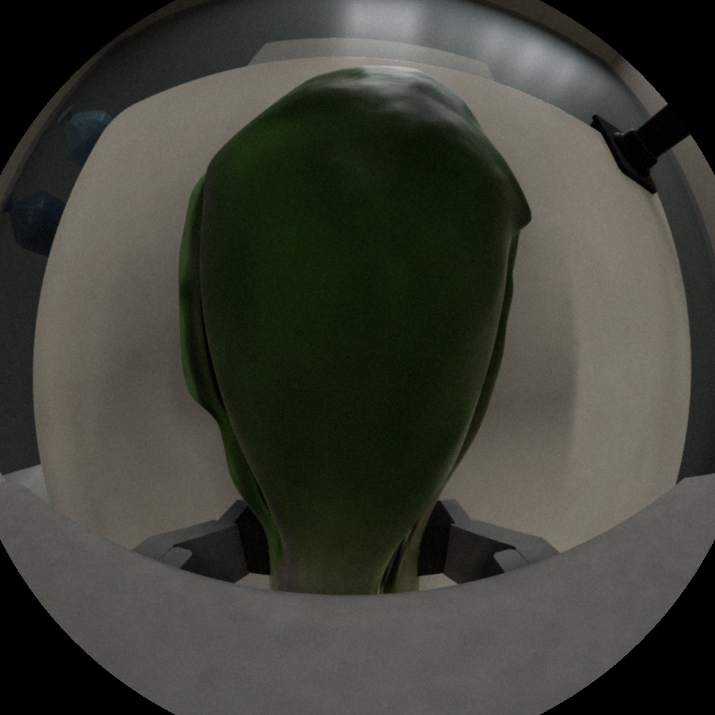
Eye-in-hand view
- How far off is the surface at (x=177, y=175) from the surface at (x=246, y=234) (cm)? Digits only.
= 15.6
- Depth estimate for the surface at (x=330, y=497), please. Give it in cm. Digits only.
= 4.0
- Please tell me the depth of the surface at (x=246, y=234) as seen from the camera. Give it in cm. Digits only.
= 3.7
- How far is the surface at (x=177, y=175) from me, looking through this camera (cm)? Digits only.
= 11.9
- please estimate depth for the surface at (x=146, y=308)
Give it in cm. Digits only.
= 11.6
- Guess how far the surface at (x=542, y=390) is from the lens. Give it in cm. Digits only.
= 12.0
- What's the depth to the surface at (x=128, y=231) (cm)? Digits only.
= 11.7
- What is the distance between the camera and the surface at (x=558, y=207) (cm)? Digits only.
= 12.5
